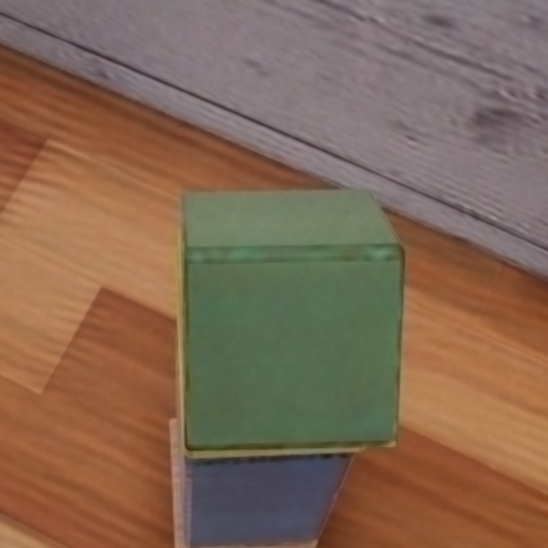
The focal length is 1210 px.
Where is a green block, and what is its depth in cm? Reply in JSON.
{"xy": [314, 277], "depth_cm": 15.7}
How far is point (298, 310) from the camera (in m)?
0.158
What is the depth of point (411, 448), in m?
0.272
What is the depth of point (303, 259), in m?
0.156
